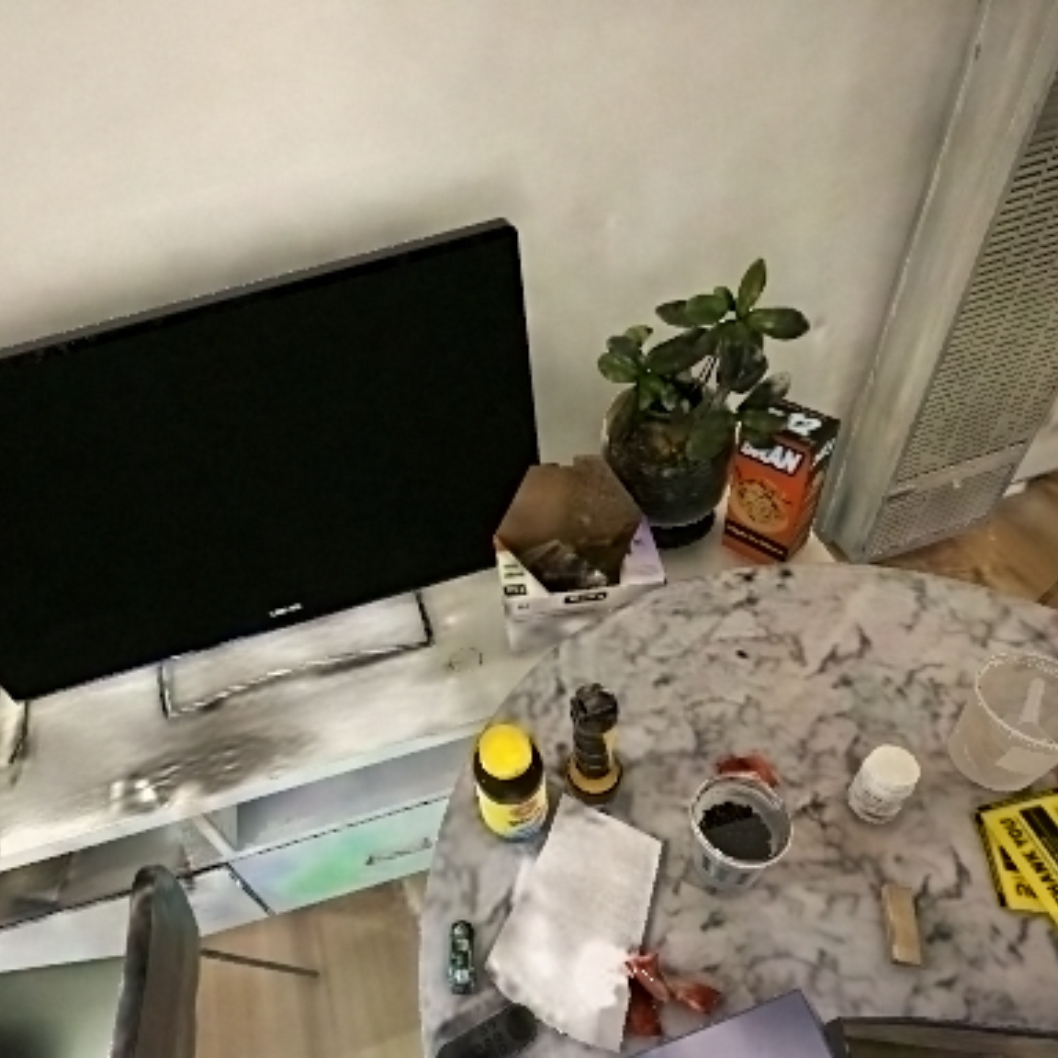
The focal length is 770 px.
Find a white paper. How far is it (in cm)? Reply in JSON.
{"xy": [541, 949], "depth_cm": 84.6}
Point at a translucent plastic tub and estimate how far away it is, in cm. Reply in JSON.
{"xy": [1007, 684], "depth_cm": 89.2}
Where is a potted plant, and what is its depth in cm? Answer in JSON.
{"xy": [651, 420], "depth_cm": 119.4}
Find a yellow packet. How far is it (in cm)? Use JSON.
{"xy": [1056, 833], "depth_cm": 84.7}
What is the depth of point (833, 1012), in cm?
77.3
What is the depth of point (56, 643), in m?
1.242
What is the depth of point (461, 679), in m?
1.258
